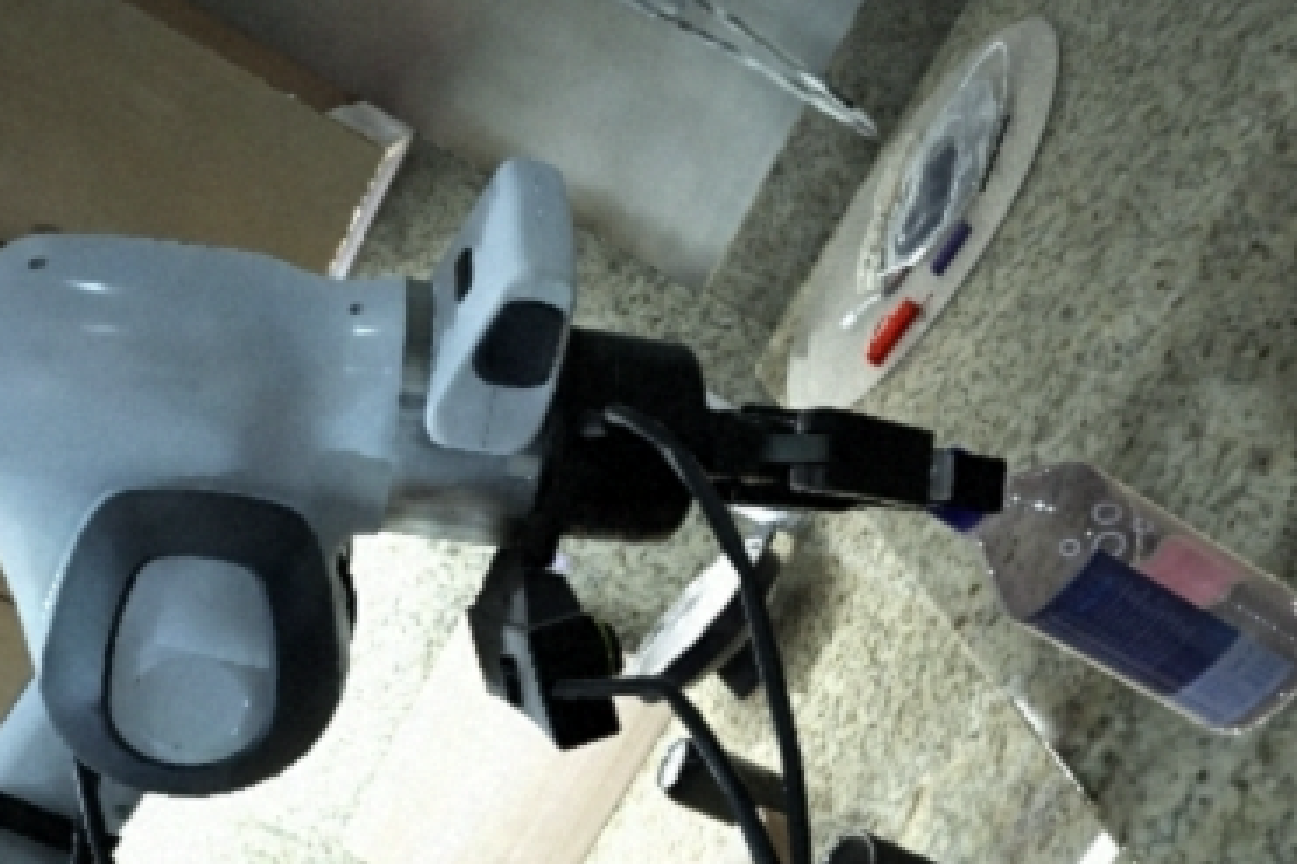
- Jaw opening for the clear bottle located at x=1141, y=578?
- 68 mm.
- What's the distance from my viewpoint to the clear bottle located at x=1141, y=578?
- 492 mm.
